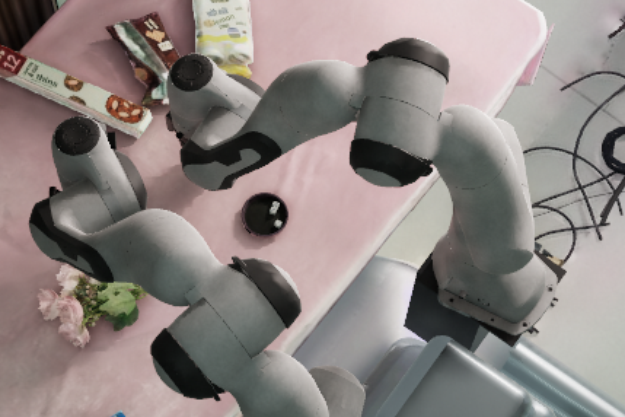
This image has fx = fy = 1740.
| the dish at pixel column 258, row 228 width | 0.08 m |
